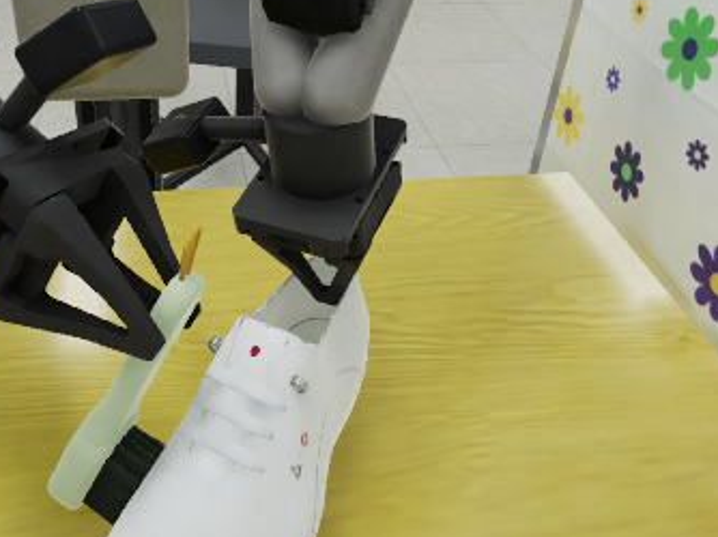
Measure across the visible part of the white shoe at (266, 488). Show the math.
Real span ~ 8.8 cm
Edges: (170, 438), (320, 517)
Span in the image = sqrt((320 - 170)**2 + (517 - 438)**2) = 170 px
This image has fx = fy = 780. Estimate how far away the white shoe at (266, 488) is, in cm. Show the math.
Depth = focal length * real span / span in the image = 780 * 8.8 / 170 = 40.4 cm
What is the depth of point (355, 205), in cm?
40.4
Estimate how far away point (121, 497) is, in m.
0.387
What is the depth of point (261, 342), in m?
0.405
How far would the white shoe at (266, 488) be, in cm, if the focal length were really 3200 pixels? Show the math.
Depth = focal length * real span / span in the image = 3200 * 8.8 / 170 = 165.6 cm
